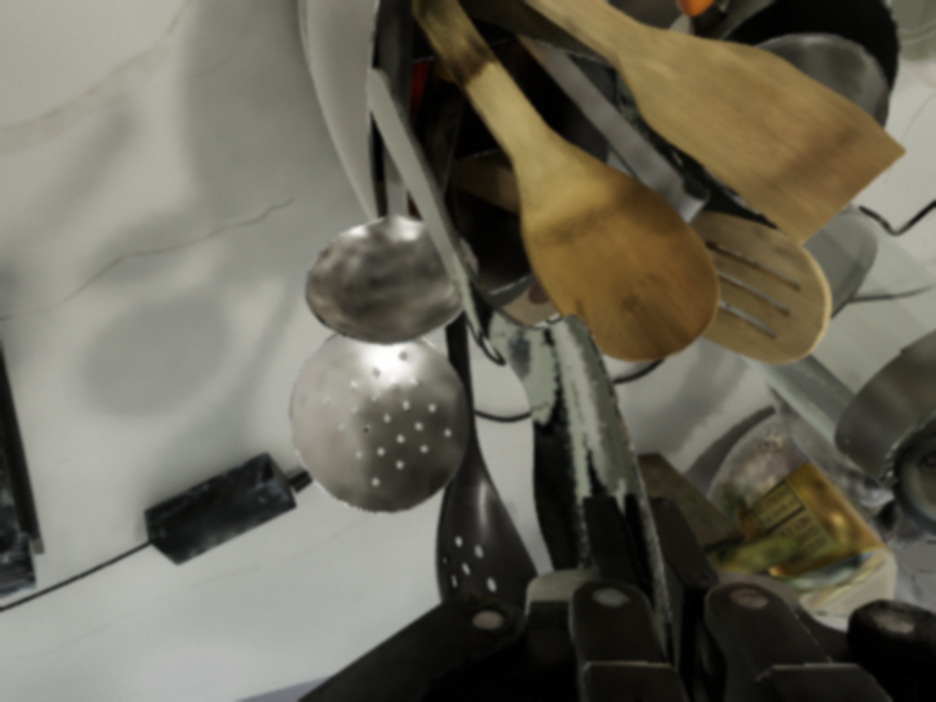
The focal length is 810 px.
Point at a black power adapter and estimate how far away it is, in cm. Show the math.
Location: (249, 487)
Opposite edges: (204, 482), (232, 539)
Span in the image = √((232 - 204)² + (539 - 482)²) = 64 px
Actual span ≈ 5.4 cm
Depth = focal length × actual span / span in the image = 810 × 5.4 / 64 = 68.3 cm
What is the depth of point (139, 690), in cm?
82.7
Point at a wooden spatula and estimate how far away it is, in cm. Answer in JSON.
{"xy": [788, 165], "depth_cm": 27.3}
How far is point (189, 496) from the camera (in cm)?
65.1
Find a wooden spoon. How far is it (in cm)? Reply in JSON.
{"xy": [587, 234], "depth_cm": 31.1}
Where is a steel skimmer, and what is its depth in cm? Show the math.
Location: (340, 468)
Opposite edges: (289, 419), (469, 430)
Span in the image = √((469 - 289)² + (430 - 419)²) = 180 px
Actual span ≈ 8.4 cm
Depth = focal length × actual span / span in the image = 810 × 8.4 / 180 = 37.8 cm
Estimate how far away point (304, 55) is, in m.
0.46
